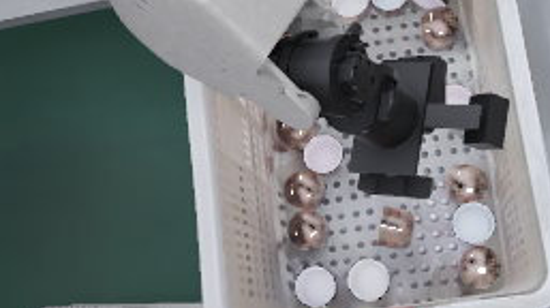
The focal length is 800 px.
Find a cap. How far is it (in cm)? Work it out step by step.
Pixel: (322, 150)
Endpoints: (303, 156), (344, 156)
Size in the image = 344 - 303 = 41 px
Physical size ≈ 5.7 cm
Distance from the camera = focal length × physical size / size in the image = 800 × 5.7 / 41 = 111.2 cm
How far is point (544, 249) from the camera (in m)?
0.763
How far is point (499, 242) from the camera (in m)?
1.056
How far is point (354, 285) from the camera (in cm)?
107.8
